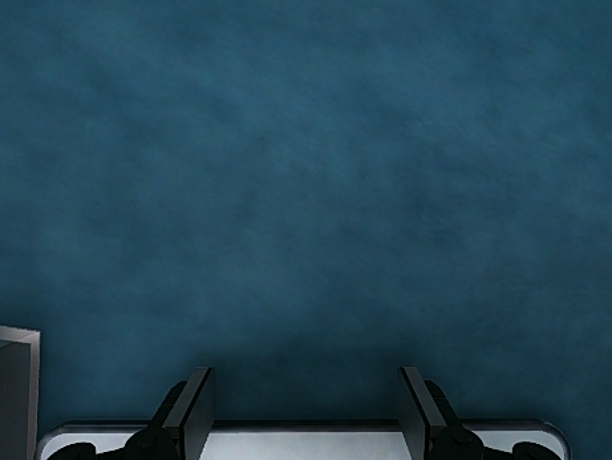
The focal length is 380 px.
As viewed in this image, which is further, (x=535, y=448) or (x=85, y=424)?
(x=85, y=424)

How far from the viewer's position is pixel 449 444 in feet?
0.352

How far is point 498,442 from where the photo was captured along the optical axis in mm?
157

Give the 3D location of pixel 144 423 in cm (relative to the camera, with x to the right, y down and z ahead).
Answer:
(-6.7, 8.0, 16.0)

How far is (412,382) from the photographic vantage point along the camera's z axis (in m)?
0.140

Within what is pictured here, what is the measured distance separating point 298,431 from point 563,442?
10.9 cm

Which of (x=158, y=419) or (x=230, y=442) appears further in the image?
(x=230, y=442)

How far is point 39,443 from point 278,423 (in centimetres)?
9.7

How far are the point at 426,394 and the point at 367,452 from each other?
4.6 centimetres

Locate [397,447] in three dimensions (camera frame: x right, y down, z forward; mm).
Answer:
(38, 89, 158)

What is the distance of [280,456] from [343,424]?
28 millimetres

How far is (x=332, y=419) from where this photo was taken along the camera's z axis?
16.2cm

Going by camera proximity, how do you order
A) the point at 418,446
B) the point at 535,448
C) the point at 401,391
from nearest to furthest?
1. the point at 535,448
2. the point at 418,446
3. the point at 401,391

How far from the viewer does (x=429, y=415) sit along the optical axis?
0.121 metres

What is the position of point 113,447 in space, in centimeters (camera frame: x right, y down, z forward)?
(-7.8, 8.9, 15.9)

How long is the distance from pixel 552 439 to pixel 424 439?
7.9cm

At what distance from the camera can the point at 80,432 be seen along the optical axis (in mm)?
159

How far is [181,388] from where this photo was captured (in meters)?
0.143

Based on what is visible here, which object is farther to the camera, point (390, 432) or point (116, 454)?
point (390, 432)

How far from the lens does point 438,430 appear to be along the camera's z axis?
0.383ft

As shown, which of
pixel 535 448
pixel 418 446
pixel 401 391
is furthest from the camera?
pixel 401 391

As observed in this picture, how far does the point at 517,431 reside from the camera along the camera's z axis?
157mm
